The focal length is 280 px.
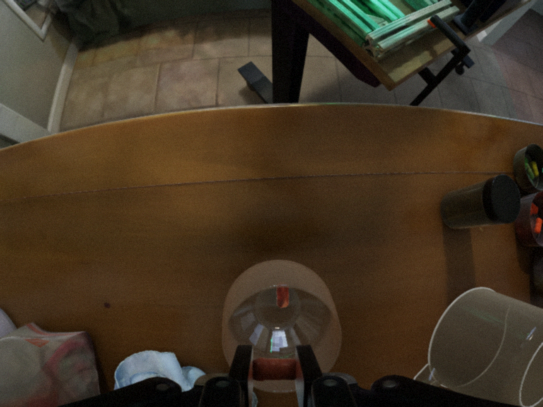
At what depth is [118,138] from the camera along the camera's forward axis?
0.28 meters

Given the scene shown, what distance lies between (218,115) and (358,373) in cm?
31.1

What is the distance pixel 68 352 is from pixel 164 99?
4.099 ft

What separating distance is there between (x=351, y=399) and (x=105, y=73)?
1707 millimetres

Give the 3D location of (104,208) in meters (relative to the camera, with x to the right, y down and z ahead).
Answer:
(-0.182, 0.005, 0.268)

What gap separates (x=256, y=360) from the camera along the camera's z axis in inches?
4.46

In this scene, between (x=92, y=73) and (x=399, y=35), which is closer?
(x=399, y=35)

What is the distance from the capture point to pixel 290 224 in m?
0.27

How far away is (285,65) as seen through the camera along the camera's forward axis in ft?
2.37

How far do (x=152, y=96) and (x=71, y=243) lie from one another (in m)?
1.17

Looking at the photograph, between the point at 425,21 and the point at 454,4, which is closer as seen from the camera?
the point at 425,21

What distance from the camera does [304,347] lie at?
0.11 m

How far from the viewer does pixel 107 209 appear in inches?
10.52

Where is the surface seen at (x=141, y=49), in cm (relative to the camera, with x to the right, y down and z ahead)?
(-71.7, -85.0, 126.5)

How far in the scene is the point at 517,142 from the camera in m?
0.28

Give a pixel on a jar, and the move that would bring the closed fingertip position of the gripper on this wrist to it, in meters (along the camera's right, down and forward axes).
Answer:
(454, 209), offset (0.183, -0.070, 0.124)

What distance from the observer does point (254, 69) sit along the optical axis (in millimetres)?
1105

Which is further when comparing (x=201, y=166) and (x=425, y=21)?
(x=425, y=21)
